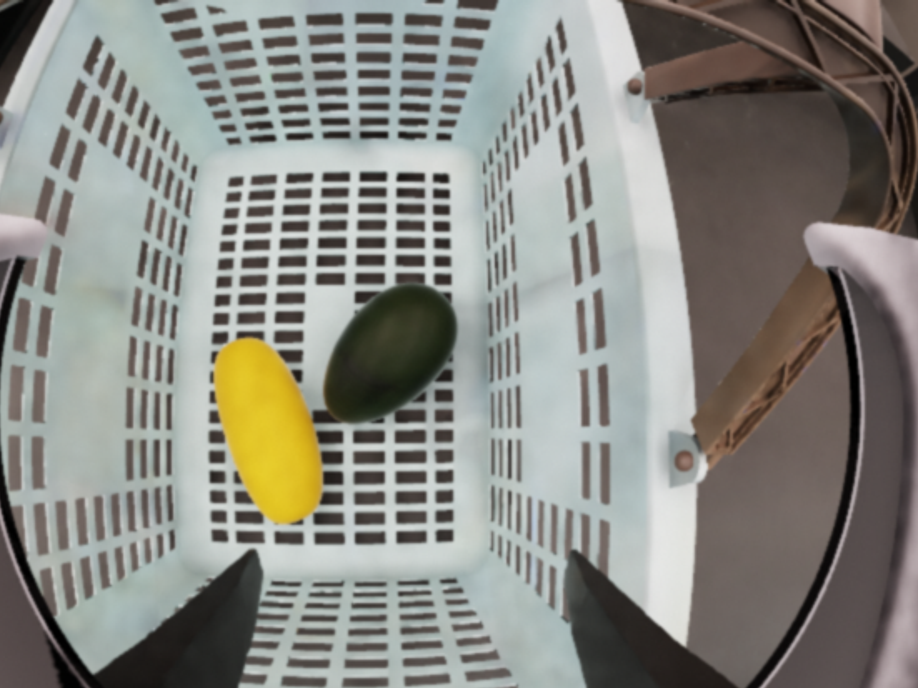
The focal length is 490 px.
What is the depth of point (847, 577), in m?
0.011
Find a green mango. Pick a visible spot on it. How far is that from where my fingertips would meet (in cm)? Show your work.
Where the fingertips would meet: at (412, 571), depth ≈ 11.4 cm
Green mango: at (384, 339), depth ≈ 27.0 cm
Forward = object depth - fingertip depth = 27.0 - 11.4 = 15.6 cm
Right of the fingertips ≈ -2.0 cm
Down from the fingertips ≈ -7.6 cm
Total distance = √(forward² + right² + down²) = √(15.6² + (-2.0)² + (-7.6)²) = 17.5 cm
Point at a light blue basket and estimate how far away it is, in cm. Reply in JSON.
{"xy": [640, 520], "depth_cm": 15.4}
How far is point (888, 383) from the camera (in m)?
0.011
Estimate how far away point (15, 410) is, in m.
0.310
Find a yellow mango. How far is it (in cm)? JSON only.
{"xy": [262, 447], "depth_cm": 26.9}
